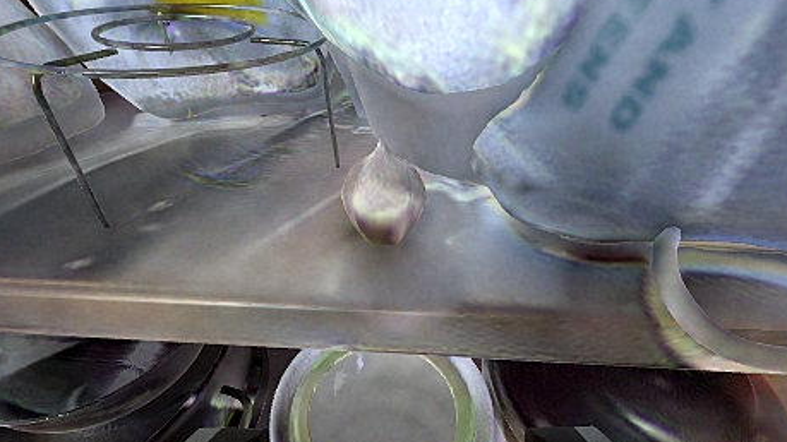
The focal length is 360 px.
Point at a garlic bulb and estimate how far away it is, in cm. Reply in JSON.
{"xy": [378, 211], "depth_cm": 15.1}
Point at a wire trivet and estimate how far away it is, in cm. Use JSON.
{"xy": [172, 47], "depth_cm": 16.0}
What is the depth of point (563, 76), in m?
0.129
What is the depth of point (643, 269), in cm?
16.6
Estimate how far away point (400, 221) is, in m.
0.155
